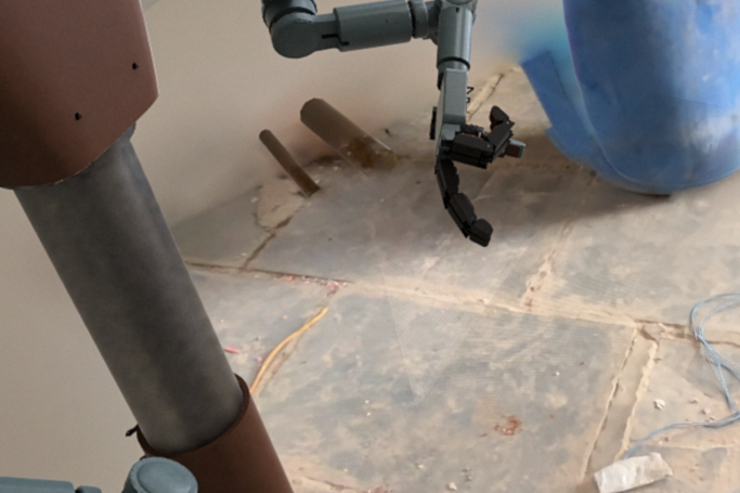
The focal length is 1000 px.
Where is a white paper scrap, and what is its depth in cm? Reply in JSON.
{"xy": [614, 476], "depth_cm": 211.8}
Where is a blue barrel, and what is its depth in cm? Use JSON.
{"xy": [665, 124], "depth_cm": 273.5}
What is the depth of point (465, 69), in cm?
137.4
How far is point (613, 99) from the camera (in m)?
2.766
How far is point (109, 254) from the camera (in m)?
1.106
